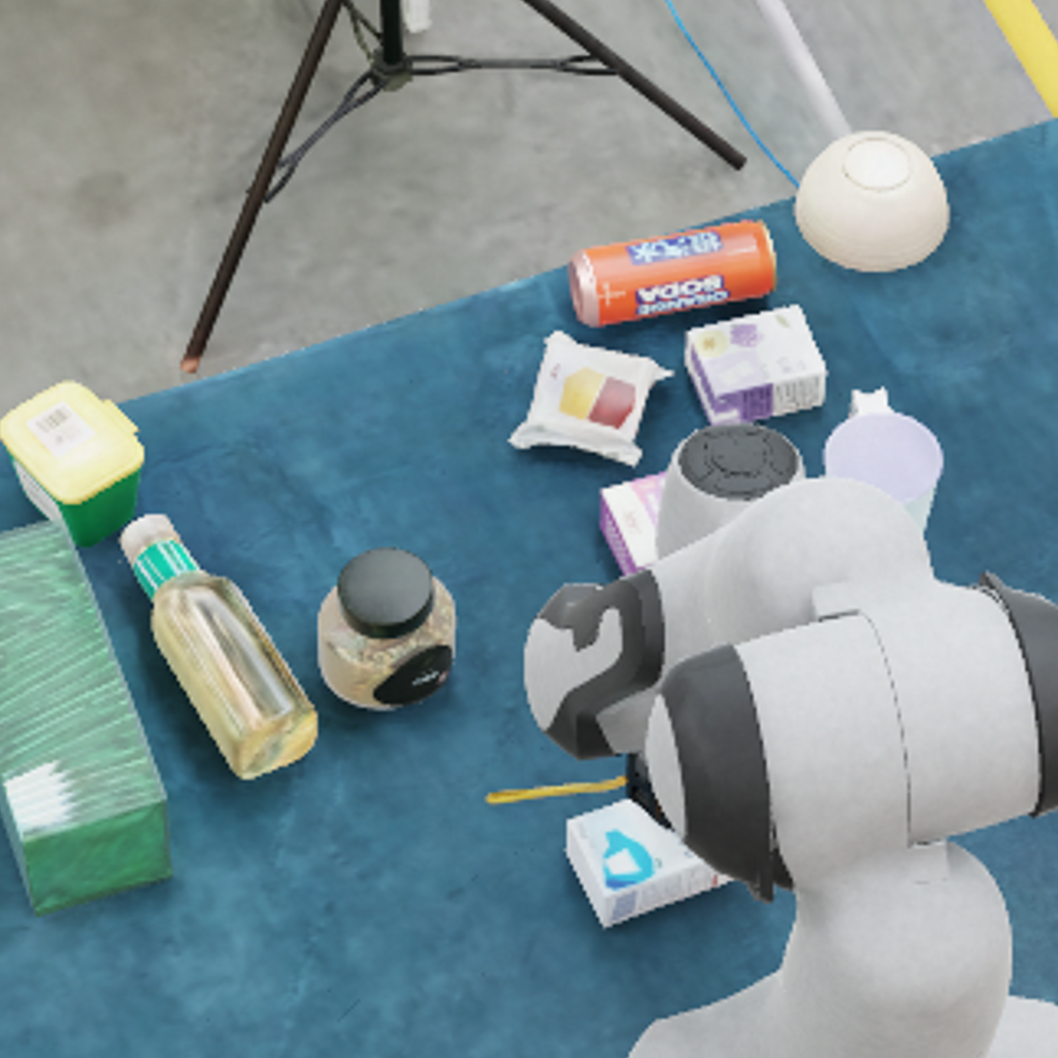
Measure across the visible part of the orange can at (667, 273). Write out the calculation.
Real size ≈ 15.2 cm
Opposite edges: (570, 291), (772, 254)
Size in pixels = √((772 − 570)² + (291 − 254)²) = 205 px
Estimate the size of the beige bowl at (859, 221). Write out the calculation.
Real size ≈ 11.2 cm
Opposite edges: (795, 201), (945, 201)
Size in pixels = 945 − 795 = 150 px
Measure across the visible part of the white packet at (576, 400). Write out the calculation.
Real size ≈ 7.8 cm
Opposite edges: (537, 386), (638, 422)
Size in pixels = √((638 − 537)² + (422 − 386)²) = 107 px
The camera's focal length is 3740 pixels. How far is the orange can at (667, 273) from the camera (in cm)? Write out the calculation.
Depth = focal length × real size ÷ size in pixels = 3740 × 15.2 ÷ 205 = 277.3 cm
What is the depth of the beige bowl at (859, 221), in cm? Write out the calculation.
Depth = focal length × real size ÷ size in pixels = 3740 × 11.2 ÷ 150 = 279.3 cm
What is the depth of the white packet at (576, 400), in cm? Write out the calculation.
Depth = focal length × real size ÷ size in pixels = 3740 × 7.8 ÷ 107 = 272.6 cm
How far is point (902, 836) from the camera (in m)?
1.730
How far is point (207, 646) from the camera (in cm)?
250.0
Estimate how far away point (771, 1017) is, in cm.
187.8
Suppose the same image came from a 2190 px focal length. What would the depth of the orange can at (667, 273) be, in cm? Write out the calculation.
Depth = focal length × real size ÷ size in pixels = 2190 × 15.2 ÷ 205 = 162.4 cm
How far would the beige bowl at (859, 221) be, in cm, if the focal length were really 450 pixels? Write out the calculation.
Depth = focal length × real size ÷ size in pixels = 450 × 11.2 ÷ 150 = 33.6 cm
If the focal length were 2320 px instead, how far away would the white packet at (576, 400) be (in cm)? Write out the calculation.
Depth = focal length × real size ÷ size in pixels = 2320 × 7.8 ÷ 107 = 169.1 cm
